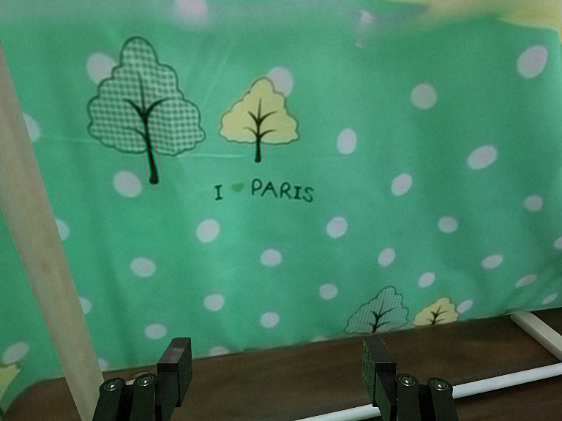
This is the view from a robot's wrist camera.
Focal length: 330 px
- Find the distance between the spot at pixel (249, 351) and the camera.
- 47.1 centimetres
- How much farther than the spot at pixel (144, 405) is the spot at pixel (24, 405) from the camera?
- 29.4 centimetres
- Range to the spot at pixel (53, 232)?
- 20.4 centimetres
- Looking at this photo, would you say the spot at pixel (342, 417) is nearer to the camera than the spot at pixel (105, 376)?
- yes
